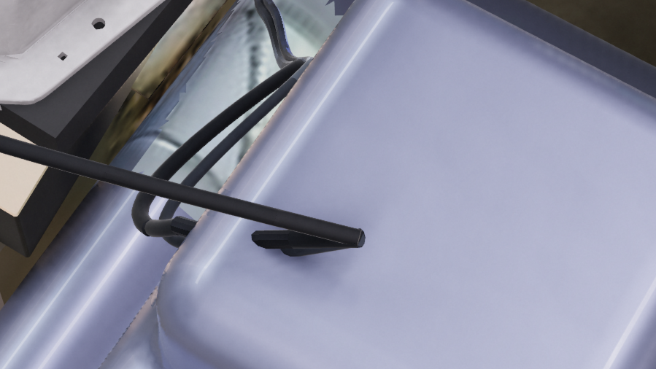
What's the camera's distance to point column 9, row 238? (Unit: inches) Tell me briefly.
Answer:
45.8 inches from the camera.
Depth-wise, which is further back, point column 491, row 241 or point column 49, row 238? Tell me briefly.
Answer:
Point column 49, row 238 is the farther one.
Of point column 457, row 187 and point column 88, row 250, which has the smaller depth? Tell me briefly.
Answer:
Point column 457, row 187, I think.
